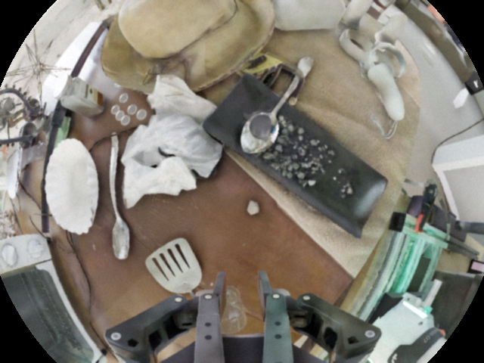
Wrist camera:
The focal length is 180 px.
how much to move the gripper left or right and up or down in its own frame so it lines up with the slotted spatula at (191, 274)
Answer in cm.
Left: 7.3 centimetres, down: 4.7 centimetres.
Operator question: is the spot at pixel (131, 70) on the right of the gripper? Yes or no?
No.
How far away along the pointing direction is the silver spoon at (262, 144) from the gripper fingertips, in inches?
Roughly 3.5 inches.
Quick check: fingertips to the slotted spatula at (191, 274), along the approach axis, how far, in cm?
Roughly 8.9 centimetres.
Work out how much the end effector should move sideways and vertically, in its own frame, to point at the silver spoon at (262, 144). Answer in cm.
Right: 2.6 centimetres, up: 13.6 centimetres.
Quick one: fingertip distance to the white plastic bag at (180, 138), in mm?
Roughly 176 millimetres.
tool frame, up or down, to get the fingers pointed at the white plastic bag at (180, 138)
Up.
